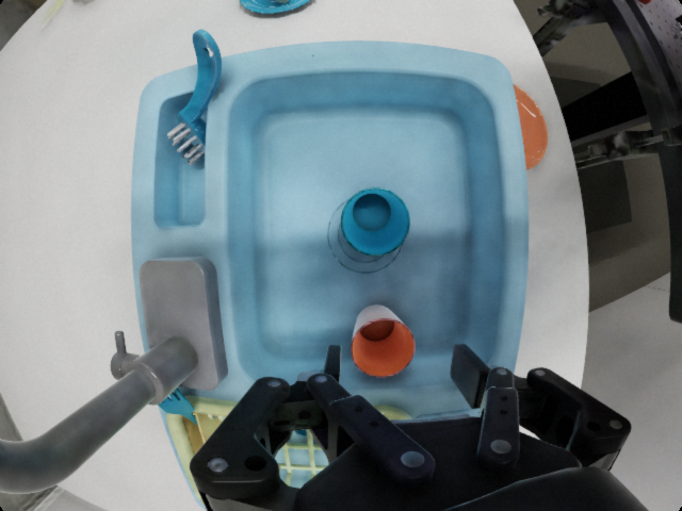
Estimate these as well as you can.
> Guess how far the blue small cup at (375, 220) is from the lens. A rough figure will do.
About 0.22 m.
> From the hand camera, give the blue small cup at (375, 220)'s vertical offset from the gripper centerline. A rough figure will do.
Nudge it 0.08 m up.
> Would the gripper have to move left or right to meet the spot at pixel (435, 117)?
The spot at pixel (435, 117)? right.
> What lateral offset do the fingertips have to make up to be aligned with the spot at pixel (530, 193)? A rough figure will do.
0.16 m right, more or less.
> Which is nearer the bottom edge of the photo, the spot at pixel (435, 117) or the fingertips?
The fingertips are nearer the bottom of the photo than the spot at pixel (435, 117).
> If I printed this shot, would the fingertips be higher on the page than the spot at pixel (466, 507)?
Yes.
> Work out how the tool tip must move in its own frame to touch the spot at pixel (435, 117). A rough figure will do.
It's 0.04 m right, 0.16 m up and 0.06 m forward.
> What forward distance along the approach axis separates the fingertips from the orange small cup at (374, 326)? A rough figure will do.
0.06 m in the pointing direction.
